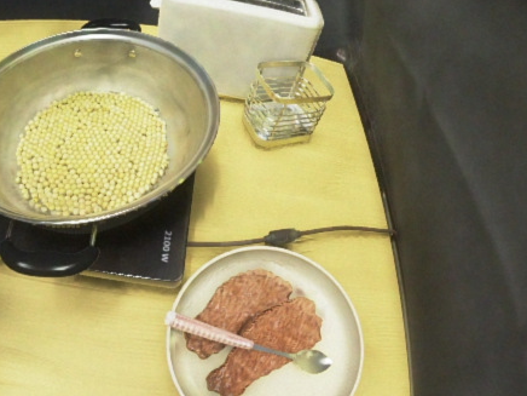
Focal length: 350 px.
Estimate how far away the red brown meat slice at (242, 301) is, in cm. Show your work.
True span ≈ 4.9 cm
Edge pixels: (227, 281), (254, 317)
Apparent span = √((254 - 227)² + (317 - 281)²) = 45 px
Distance = focal length · true span / apparent span = 350 · 4.9 / 45 = 38.1 cm
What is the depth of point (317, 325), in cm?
37.0
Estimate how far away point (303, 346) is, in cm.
35.7
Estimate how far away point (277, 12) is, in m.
0.409
